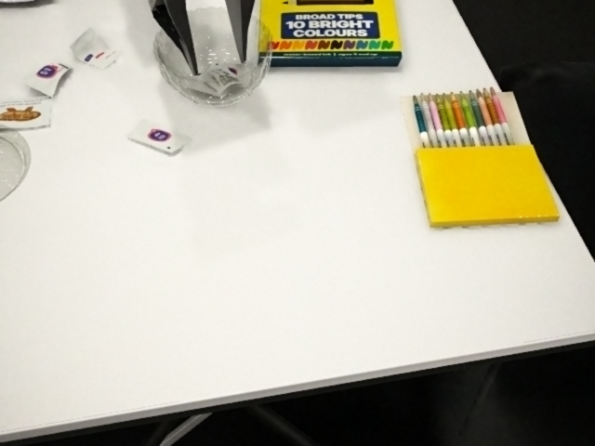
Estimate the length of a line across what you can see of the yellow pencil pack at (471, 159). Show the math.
True size: about 12.5 cm
Endpoints: (417, 172), (533, 146)
Size in the image = sqrt((533 - 417)^2 + (172 - 146)^2) = 119 px
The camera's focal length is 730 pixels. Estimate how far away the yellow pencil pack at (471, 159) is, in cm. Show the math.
Depth = focal length * true size / size in the image = 730 * 12.5 / 119 = 76.7 cm
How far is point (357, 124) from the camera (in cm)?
77.5
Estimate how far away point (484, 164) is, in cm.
72.6
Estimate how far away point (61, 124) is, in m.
0.77
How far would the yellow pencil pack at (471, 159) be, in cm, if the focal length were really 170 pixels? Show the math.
Depth = focal length * true size / size in the image = 170 * 12.5 / 119 = 17.9 cm
